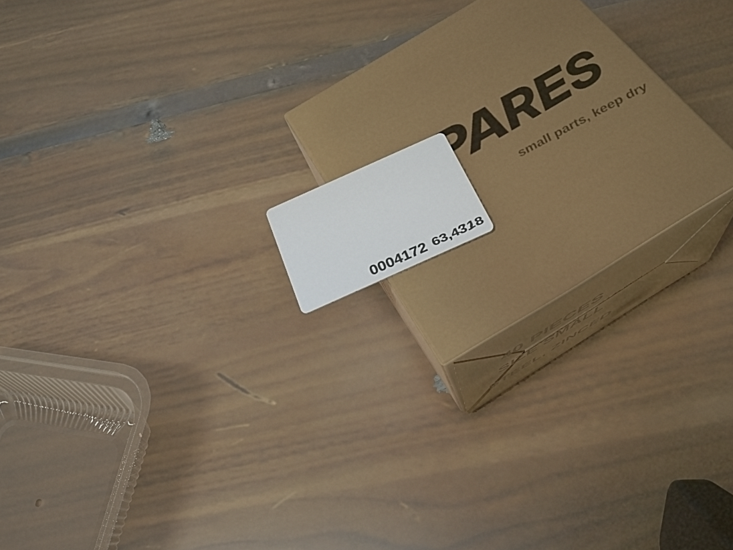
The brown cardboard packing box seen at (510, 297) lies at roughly 10.6 inches from the camera.
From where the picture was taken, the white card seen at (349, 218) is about 11.6 inches away.
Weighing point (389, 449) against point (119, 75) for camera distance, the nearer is point (389, 449).
